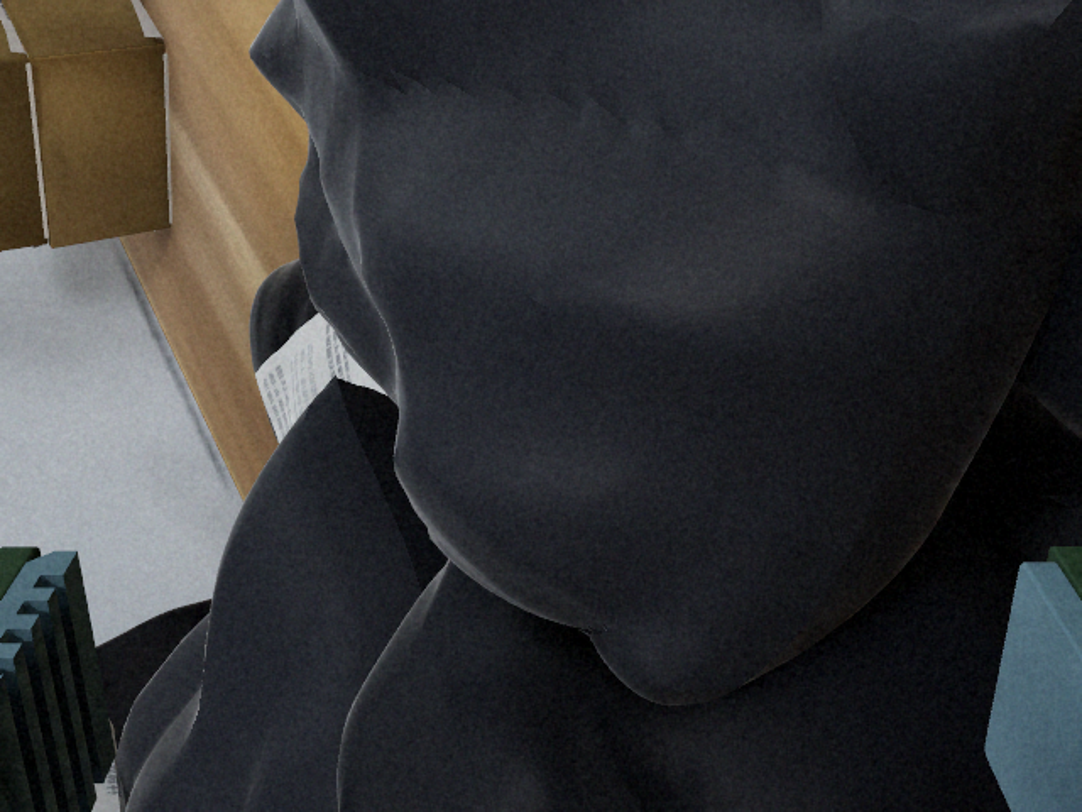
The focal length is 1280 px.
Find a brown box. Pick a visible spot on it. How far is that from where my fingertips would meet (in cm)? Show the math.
Where the fingertips would meet: pixel (544, 658), depth ≈ 12.2 cm
Brown box: pixel (100, 127), depth ≈ 74.4 cm
Ahead = object depth − fingertip depth = 74.4 − 12.2 = 62.2 cm
Right of the fingertips ≈ -25.6 cm
Down from the fingertips ≈ -18.6 cm
Total distance = √(ahead² + right² + down²) = √(62.2² + (-25.6)² + (-18.6)²) = 69.8 cm
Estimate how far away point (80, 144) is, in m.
0.74
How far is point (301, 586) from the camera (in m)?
0.28
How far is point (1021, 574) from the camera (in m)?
0.12
